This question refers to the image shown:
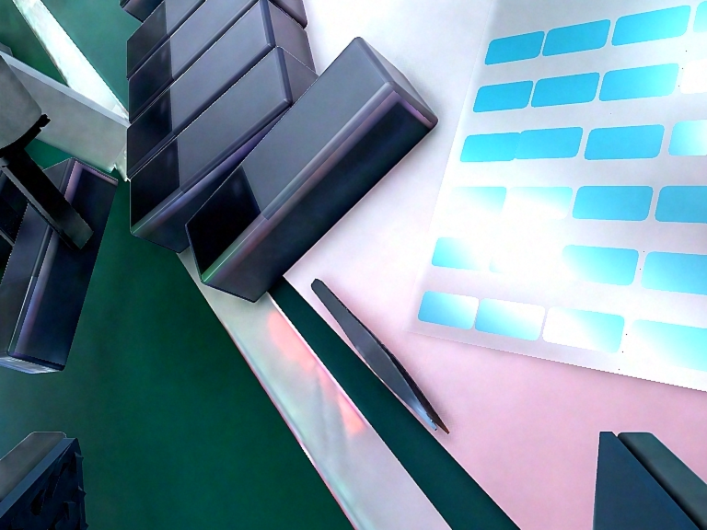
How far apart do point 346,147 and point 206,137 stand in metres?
0.13

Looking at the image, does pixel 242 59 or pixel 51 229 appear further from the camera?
pixel 51 229

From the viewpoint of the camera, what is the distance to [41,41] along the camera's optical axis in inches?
35.44

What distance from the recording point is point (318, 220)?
376 millimetres

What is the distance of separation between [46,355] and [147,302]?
8.5cm

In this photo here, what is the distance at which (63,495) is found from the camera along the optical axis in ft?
0.33

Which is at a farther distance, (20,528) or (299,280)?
(299,280)

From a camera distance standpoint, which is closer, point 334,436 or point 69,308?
point 334,436

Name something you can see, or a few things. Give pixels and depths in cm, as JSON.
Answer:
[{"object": "black tweezers", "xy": [356, 335], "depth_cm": 33.3}, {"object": "white rail", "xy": [381, 484], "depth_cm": 30.6}]

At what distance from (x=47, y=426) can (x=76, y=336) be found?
8.1cm

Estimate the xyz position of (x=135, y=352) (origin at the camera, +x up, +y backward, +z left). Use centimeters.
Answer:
(-6.9, -50.5, 17.2)

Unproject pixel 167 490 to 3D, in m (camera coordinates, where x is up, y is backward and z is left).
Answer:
(-0.150, -0.426, 0.124)

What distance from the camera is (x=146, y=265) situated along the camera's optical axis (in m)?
0.54

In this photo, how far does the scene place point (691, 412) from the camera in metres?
0.23

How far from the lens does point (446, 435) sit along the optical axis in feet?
0.95

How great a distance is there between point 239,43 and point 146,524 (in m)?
0.33

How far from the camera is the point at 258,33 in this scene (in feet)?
1.40

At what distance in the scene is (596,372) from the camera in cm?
25.6
